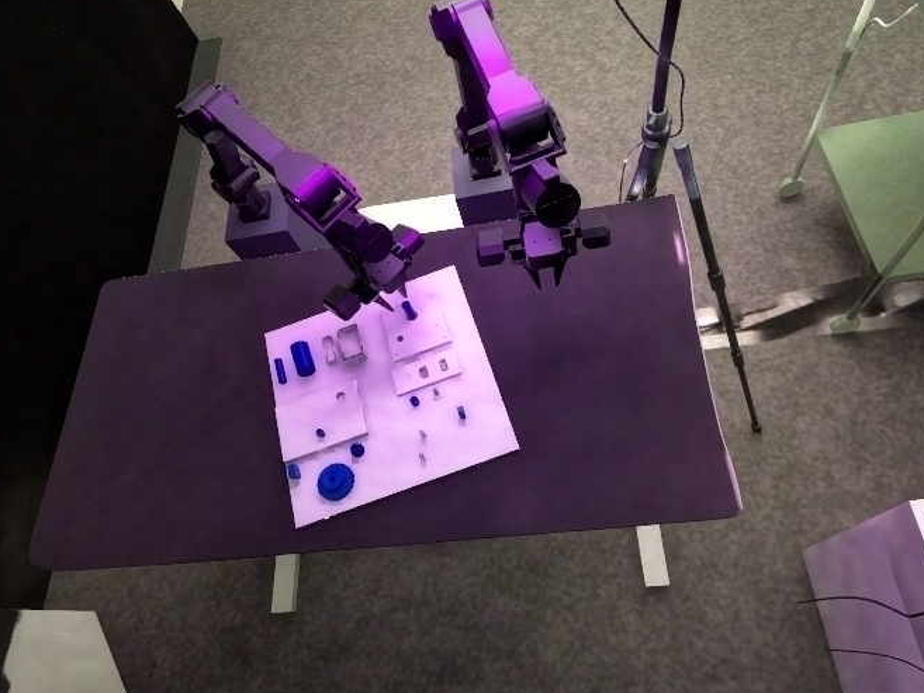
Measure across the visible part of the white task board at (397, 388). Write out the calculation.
Real size ≈ 38.0 cm
Endpoints: (278, 431), (486, 357)
Size in the image = sqrt((486 - 278)^2 + (431 - 357)^2) = 221 px
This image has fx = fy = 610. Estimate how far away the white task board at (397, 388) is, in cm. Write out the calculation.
Distance from the camera = focal length * real size / size in the image = 610 * 38.0 / 221 = 104.9 cm
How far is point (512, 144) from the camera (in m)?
0.74
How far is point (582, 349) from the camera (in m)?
1.03
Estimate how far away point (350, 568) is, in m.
1.79
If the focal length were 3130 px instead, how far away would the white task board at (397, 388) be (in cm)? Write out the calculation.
Distance from the camera = focal length * real size / size in the image = 3130 * 38.0 / 221 = 538.2 cm
